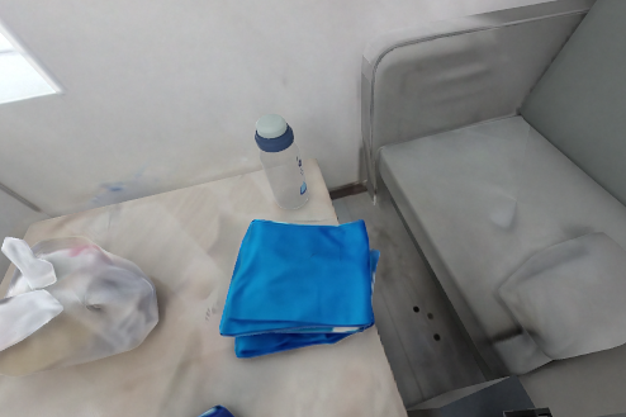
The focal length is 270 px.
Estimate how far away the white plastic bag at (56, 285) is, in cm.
43.6
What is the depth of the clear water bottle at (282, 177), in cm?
56.2
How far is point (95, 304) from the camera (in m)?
0.432
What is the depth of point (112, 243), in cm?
61.5
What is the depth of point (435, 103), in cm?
85.7
